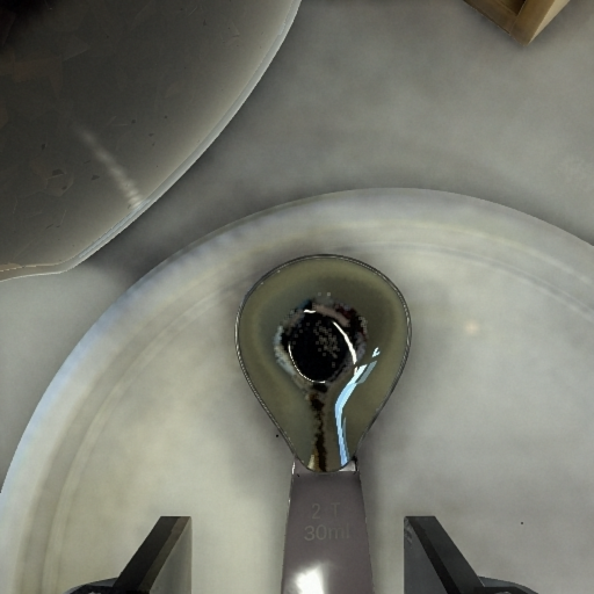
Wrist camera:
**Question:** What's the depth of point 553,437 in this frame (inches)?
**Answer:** The camera is 6.5 inches from point 553,437.

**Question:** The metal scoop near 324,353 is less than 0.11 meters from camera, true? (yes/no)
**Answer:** No

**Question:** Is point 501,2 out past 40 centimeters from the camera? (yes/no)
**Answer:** No

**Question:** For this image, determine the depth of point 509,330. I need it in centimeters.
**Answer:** Roughly 16.9 centimeters from the viewpoint.

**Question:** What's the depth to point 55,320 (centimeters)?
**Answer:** Depth: 17.7 centimeters.

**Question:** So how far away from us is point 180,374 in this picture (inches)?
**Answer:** Its depth is about 6.5 inches.

